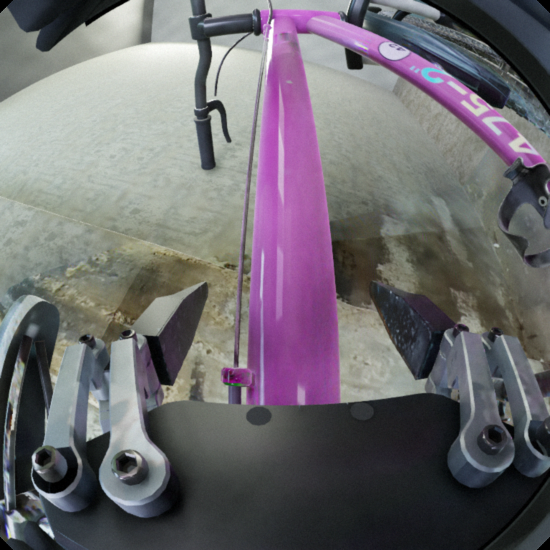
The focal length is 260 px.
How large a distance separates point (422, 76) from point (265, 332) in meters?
0.29

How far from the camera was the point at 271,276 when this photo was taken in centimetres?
10.4

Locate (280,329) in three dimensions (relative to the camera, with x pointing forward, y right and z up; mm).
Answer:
(96, 2, -20)

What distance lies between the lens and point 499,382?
18.5cm

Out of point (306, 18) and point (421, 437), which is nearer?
point (421, 437)

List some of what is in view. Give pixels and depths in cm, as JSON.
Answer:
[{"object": "black bottle cage", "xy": [523, 184], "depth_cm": 15.2}, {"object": "bicycle", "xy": [297, 219], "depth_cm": 11.2}]

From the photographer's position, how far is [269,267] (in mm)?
106

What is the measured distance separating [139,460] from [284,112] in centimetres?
17.2

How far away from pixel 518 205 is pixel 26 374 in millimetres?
397

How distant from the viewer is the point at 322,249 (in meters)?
0.11

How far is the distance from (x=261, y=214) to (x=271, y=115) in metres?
0.08

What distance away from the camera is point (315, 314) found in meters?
0.10

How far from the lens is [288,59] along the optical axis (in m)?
0.17

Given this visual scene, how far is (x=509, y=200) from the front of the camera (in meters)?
0.17

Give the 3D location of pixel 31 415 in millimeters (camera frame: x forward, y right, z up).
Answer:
(95, -151, -87)

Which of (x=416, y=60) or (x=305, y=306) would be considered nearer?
(x=305, y=306)

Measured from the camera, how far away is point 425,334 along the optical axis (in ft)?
0.24

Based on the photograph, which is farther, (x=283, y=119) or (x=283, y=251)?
(x=283, y=119)
